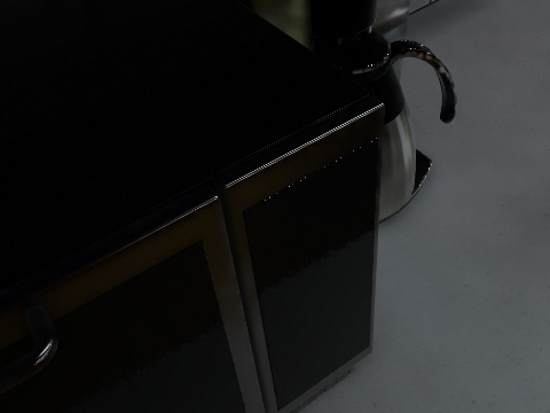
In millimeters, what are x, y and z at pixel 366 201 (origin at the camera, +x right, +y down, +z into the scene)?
(66, -4, 432)

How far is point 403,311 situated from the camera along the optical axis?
65.2 centimetres

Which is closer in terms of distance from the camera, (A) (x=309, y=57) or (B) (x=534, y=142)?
(A) (x=309, y=57)

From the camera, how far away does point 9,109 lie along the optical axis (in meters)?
0.415

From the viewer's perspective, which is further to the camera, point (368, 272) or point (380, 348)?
point (380, 348)

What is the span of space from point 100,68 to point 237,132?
133 millimetres

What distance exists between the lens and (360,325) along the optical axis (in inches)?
21.26

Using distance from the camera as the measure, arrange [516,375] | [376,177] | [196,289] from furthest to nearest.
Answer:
[516,375]
[376,177]
[196,289]

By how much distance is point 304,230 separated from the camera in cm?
40.9

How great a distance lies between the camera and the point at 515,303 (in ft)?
2.111

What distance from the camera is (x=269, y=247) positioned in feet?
1.304

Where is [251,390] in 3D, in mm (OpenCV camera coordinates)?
(-19, 148, 486)

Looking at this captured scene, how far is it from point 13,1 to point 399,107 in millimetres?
391

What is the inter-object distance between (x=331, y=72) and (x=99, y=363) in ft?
0.779

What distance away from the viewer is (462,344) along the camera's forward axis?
0.616m

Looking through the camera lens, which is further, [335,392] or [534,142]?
[534,142]

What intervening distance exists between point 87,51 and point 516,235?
0.519 metres

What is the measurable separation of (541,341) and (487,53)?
548mm

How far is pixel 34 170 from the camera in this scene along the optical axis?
36.9 centimetres

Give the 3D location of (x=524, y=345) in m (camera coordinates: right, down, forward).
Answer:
(0.256, 0.143, 0.607)

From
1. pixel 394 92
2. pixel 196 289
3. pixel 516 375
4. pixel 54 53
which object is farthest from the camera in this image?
pixel 394 92

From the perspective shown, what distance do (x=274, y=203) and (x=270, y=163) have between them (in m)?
0.030

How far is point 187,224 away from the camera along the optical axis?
0.338 meters
